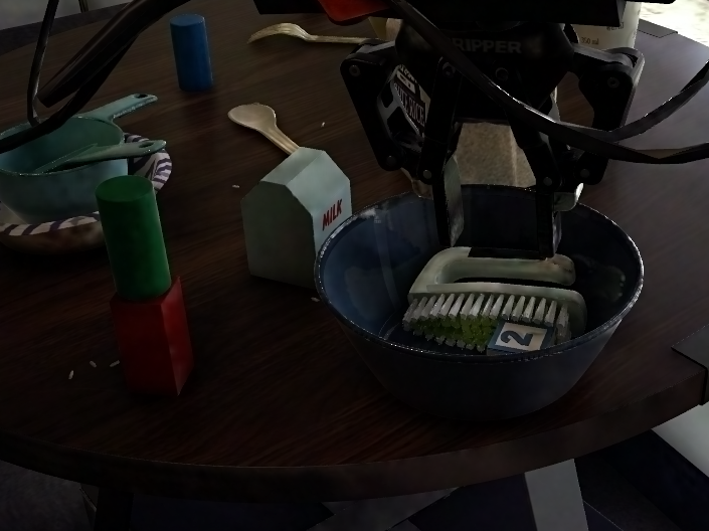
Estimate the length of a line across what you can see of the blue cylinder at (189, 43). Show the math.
True size: about 6.6 cm
Edges: (185, 14), (196, 91)
Size in the image = sqrt((196 - 185)^2 + (91 - 14)^2) = 78 px
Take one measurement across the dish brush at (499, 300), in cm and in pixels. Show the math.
True size: about 10.4 cm
Edges: (408, 300), (584, 300)
Size in the image = 584 - 408 = 176 px
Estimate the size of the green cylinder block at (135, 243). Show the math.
True size: about 6.5 cm
Edges: (120, 176), (148, 299)
Size in the image = sqrt((148 - 120)^2 + (299 - 176)^2) = 126 px
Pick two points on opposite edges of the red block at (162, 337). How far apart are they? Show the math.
True size: about 3.9 cm
Edges: (118, 346), (189, 332)
Size in the image = sqrt((189 - 118)^2 + (346 - 332)^2) = 72 px
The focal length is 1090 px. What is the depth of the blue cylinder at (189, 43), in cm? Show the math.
Distance from the camera = focal length * true size / size in the image = 1090 * 6.6 / 78 = 92.2 cm
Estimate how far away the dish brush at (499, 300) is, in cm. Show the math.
Distance from the camera = focal length * true size / size in the image = 1090 * 10.4 / 176 = 64.4 cm
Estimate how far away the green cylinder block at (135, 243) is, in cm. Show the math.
Distance from the camera = focal length * true size / size in the image = 1090 * 6.5 / 126 = 56.2 cm
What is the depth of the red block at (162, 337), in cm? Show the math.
Distance from the camera = focal length * true size / size in the image = 1090 * 3.9 / 72 = 59.0 cm
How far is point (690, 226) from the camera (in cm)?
74.5
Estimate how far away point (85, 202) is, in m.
0.72
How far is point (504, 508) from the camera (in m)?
1.11
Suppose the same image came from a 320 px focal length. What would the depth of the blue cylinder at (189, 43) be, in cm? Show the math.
Distance from the camera = focal length * true size / size in the image = 320 * 6.6 / 78 = 27.1 cm
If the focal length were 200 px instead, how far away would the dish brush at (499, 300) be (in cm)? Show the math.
Distance from the camera = focal length * true size / size in the image = 200 * 10.4 / 176 = 11.8 cm
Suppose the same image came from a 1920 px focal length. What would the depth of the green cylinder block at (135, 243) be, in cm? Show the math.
Distance from the camera = focal length * true size / size in the image = 1920 * 6.5 / 126 = 99.0 cm
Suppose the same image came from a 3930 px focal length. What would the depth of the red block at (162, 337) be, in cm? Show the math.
Distance from the camera = focal length * true size / size in the image = 3930 * 3.9 / 72 = 212.9 cm
